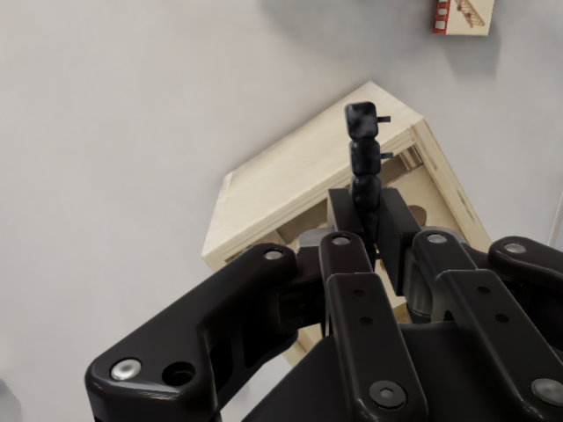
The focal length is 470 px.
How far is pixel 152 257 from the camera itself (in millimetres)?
423

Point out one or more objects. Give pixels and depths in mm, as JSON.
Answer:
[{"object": "black segmented strip", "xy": [365, 195], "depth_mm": 161}]

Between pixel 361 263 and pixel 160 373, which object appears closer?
pixel 160 373

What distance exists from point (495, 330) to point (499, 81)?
33.6cm

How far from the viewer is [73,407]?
0.488m

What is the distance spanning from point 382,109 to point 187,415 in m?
0.241

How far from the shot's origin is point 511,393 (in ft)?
0.242

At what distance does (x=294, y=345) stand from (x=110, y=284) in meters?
0.218

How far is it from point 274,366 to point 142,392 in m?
0.412

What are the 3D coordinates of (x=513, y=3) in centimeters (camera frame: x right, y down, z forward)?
(17.1, -15.3, 34.8)

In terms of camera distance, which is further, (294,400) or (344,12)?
(344,12)

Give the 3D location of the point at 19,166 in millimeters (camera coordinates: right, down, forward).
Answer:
(-215, -36, 388)

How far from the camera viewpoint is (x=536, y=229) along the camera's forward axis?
42.0 centimetres

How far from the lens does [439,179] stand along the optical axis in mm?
248

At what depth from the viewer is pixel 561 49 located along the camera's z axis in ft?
1.186

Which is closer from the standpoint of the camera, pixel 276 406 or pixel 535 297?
pixel 276 406

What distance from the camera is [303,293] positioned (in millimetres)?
121

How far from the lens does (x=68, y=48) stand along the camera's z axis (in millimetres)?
354
